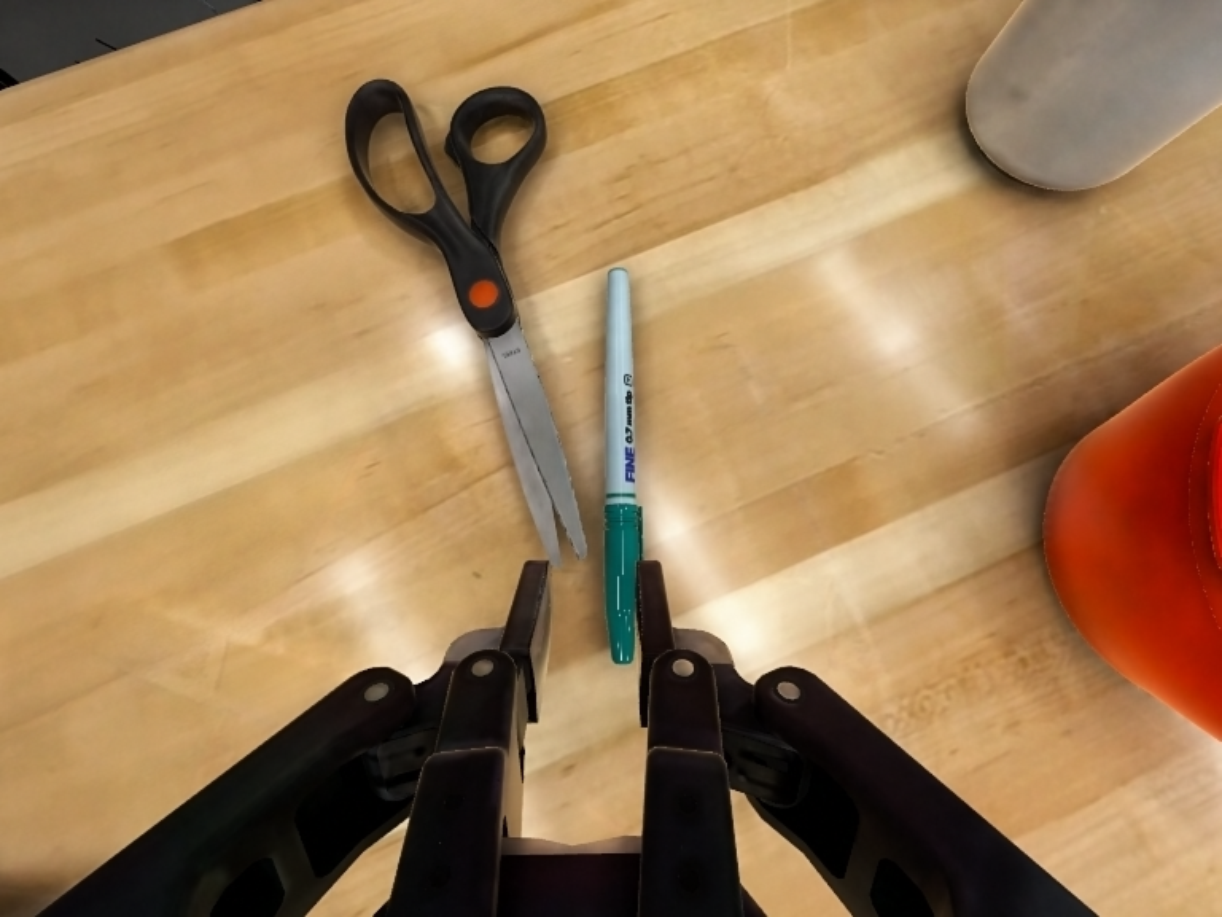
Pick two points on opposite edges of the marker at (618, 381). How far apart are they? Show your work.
Real span ≈ 8.7 cm
Endpoints: (616, 267), (621, 502)
Span in the image = √((621 - 616)² + (502 - 267)²) = 235 px
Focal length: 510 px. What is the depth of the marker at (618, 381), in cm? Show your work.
Distance from the camera = focal length × real span / span in the image = 510 × 8.7 / 235 = 18.9 cm
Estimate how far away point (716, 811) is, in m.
0.067
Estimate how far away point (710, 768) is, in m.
0.073
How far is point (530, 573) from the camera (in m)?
0.132
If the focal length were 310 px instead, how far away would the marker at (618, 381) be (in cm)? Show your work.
Distance from the camera = focal length × real span / span in the image = 310 × 8.7 / 235 = 11.5 cm
